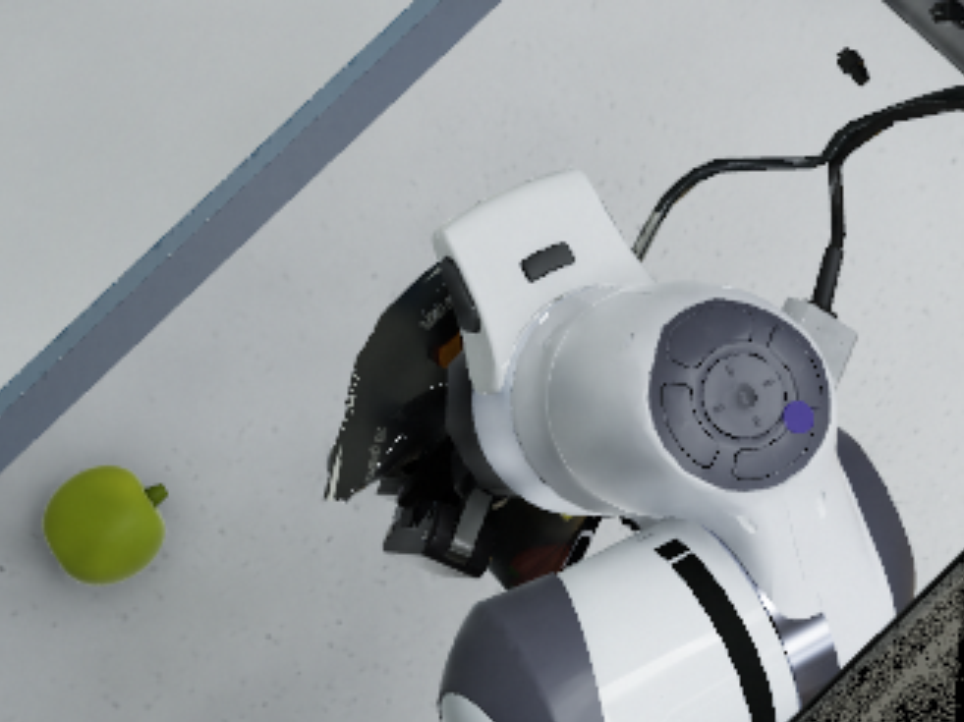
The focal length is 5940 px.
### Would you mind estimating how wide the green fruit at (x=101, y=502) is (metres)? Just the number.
0.06

